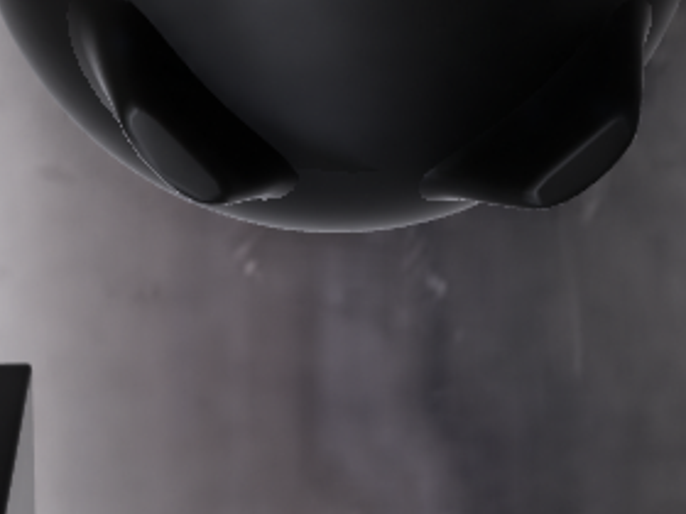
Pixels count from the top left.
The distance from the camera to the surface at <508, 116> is 279mm.
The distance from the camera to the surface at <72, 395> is 342mm.
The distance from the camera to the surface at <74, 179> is 326mm.
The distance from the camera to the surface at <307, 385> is 348mm.
